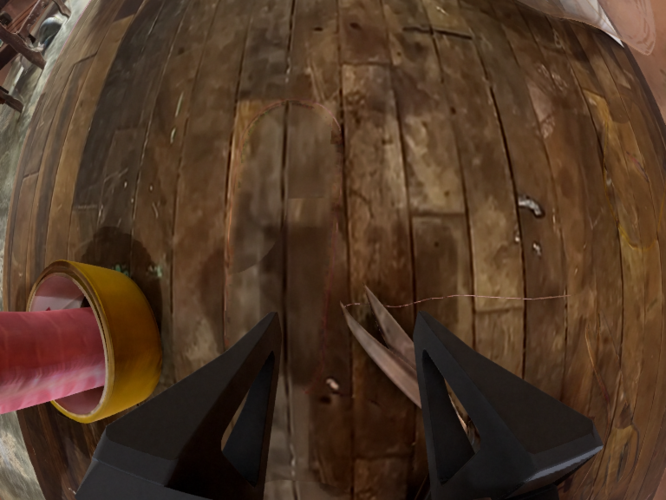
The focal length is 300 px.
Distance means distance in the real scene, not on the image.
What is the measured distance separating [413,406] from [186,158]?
204mm

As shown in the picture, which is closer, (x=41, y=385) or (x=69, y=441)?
(x=41, y=385)

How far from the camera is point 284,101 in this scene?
0.175m

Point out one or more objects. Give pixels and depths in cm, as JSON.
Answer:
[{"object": "yellow tape roll", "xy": [136, 356], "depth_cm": 13.1}, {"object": "black handled scissors", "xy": [401, 357], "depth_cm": 14.8}]

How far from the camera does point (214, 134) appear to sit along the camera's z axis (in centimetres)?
17.4

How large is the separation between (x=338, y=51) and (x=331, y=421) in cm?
23.7

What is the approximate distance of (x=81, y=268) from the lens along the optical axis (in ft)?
0.392

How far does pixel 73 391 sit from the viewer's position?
0.105 metres

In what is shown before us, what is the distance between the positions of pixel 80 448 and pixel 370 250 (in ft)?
0.937

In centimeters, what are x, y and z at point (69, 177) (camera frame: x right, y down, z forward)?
(-21.8, -6.0, 17.7)

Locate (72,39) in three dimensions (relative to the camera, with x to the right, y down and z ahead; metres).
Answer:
(-0.325, -0.263, 0.206)

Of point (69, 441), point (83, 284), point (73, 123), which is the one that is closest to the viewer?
point (83, 284)

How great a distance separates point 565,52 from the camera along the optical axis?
0.179m

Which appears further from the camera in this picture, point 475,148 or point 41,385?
point 475,148

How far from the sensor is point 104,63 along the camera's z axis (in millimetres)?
192

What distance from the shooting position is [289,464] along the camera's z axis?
0.482ft

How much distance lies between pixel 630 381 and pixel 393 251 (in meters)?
0.235

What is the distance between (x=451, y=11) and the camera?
0.605 feet
